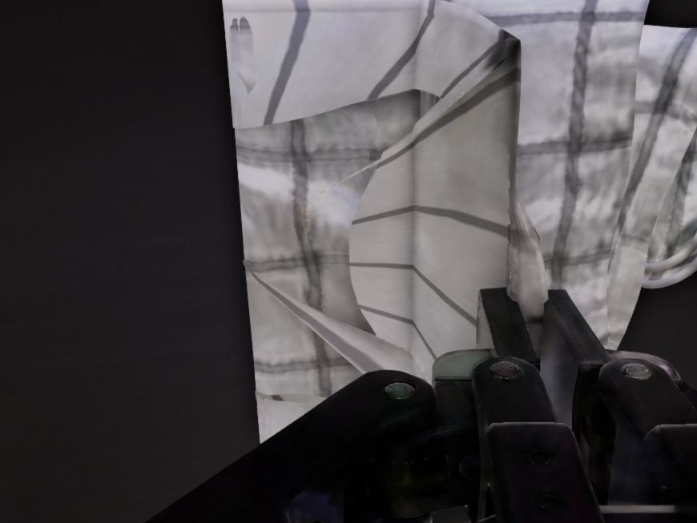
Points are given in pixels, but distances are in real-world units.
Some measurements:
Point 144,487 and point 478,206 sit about 0.168 meters from each other.
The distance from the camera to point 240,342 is 0.243 meters.
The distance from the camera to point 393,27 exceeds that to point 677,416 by 0.082 meters.
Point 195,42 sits 0.203 meters from the camera.
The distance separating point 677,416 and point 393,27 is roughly 0.122 meters.
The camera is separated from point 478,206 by 0.179 meters.
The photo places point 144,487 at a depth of 0.269 meters.
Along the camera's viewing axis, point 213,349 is 0.244 meters out.
